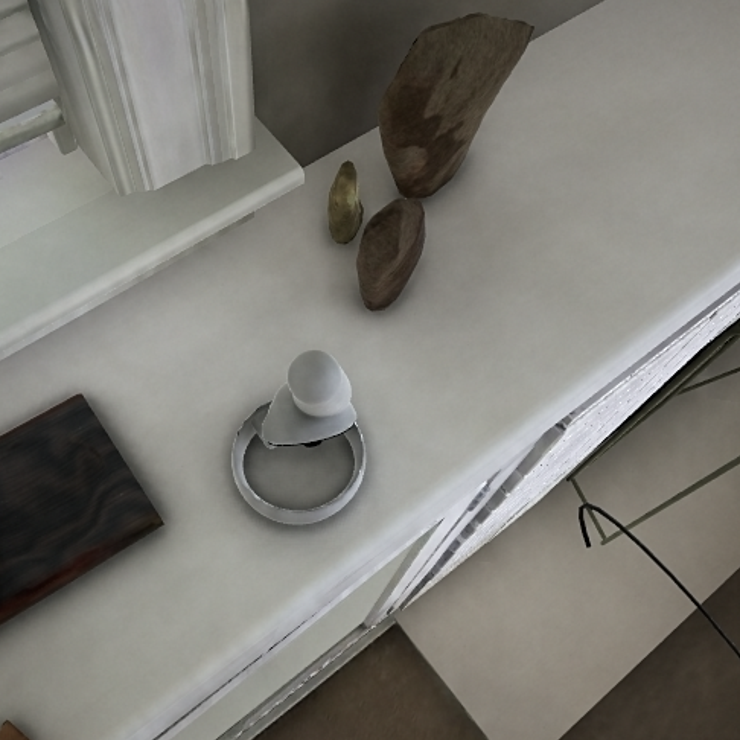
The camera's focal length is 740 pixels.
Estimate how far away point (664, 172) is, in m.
0.666
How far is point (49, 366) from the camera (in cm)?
54.9
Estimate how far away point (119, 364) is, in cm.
55.4
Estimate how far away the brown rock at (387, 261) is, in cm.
56.1
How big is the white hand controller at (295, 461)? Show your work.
Physical span ≈ 10.2 cm
Opposite edges: (257, 510), (351, 392)
Span in the image = √((351 − 257)² + (510 − 392)²) = 151 px
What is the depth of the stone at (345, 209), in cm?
57.8
